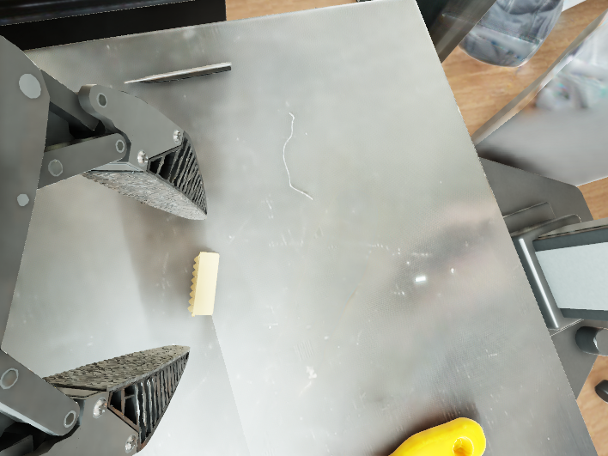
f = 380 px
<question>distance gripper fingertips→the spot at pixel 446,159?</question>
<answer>Measured from the fingertips, the spot at pixel 446,159 is 18.1 centimeters away.</answer>
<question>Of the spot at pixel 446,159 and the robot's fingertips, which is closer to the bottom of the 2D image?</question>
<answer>The robot's fingertips are nearer the bottom of the 2D image than the spot at pixel 446,159.</answer>
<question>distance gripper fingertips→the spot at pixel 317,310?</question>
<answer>Measured from the fingertips, the spot at pixel 317,310 is 7.1 centimeters away.</answer>
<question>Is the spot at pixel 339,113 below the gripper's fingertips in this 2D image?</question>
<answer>No.</answer>
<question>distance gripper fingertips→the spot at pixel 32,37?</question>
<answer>Measured from the fingertips, the spot at pixel 32,37 is 43.3 centimeters away.</answer>
